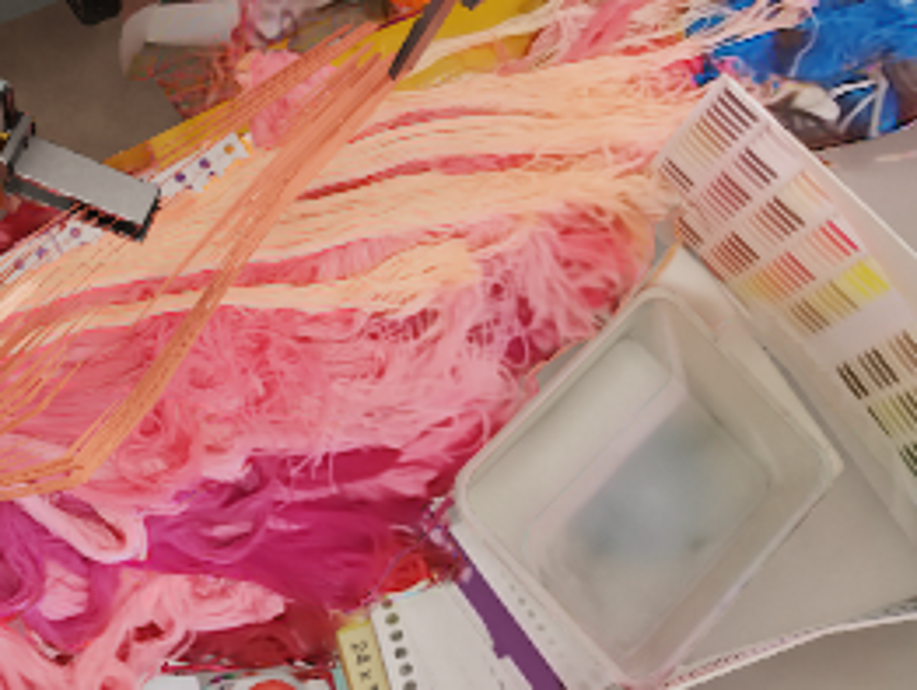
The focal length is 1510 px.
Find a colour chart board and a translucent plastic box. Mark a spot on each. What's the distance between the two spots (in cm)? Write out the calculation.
Colour chart board: pixel (803, 243), depth ≈ 118.7 cm
Translucent plastic box: pixel (708, 492), depth ≈ 127.7 cm
Gap across the image ≈ 22.2 cm
Depth gap = 127.7 − 118.7 = 9.0 cm
Straight-line distance = √(gap across the image² + depth gap²) = √(22.2² + 9.0²) = 24.0 cm
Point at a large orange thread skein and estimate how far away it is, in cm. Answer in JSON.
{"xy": [365, 85], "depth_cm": 103.9}
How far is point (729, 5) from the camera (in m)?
1.361
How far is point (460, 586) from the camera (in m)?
1.236
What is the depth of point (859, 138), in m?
1.382
